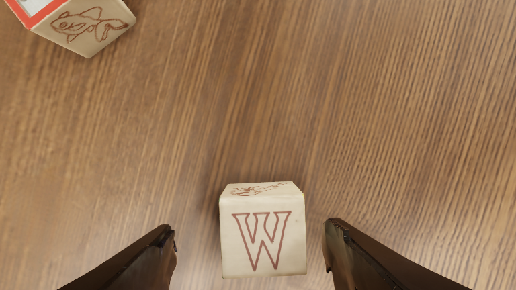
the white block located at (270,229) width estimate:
30 millimetres
